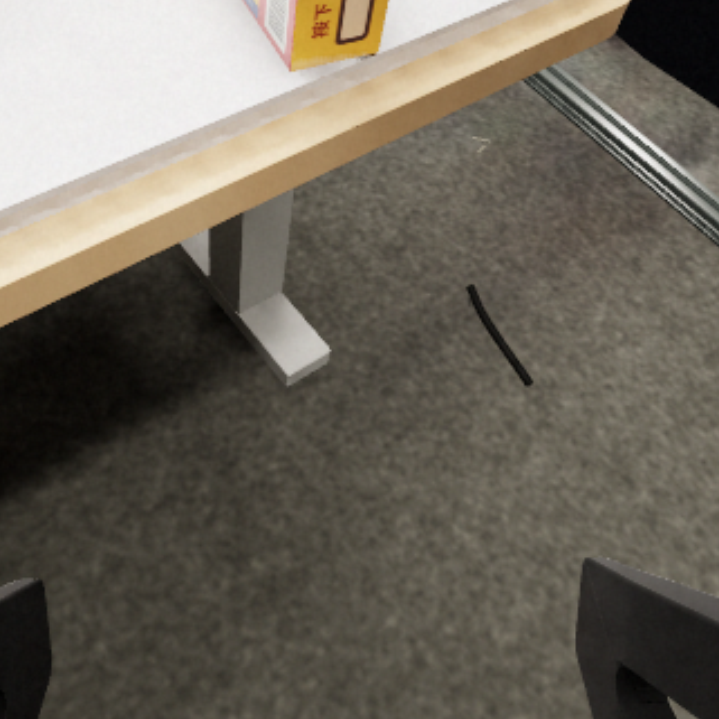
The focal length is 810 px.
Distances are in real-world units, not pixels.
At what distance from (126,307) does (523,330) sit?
545 millimetres

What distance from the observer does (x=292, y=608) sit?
900 mm

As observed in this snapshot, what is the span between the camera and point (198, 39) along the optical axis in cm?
39.2

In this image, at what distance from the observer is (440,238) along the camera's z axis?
1.216 metres

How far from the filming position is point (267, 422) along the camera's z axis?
1.014m

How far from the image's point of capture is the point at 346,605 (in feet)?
2.987

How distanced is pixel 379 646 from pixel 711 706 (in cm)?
86.5

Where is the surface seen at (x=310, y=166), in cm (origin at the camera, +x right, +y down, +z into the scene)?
(-2.5, -9.7, 40.5)

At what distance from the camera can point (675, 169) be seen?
131.4 cm

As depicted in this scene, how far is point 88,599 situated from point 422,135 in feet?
2.850

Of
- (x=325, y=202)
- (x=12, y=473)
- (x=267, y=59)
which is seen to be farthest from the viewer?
(x=325, y=202)

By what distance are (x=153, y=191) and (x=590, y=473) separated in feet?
2.665

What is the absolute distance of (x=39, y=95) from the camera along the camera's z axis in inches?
14.03

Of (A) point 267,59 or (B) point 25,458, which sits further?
(B) point 25,458

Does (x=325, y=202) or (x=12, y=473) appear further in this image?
(x=325, y=202)

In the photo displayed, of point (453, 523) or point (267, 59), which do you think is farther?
point (453, 523)

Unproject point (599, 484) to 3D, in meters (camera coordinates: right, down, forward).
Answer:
(0.300, 0.156, 1.038)

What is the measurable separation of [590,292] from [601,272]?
4.7 centimetres

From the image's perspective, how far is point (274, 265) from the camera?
101.7 cm

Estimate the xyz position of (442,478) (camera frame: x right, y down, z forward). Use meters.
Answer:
(0.101, 0.145, 1.010)

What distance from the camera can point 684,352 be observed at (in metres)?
1.170

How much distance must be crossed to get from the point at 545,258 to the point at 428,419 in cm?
34.5

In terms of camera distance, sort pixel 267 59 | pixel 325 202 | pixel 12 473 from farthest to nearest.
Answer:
pixel 325 202 > pixel 12 473 > pixel 267 59
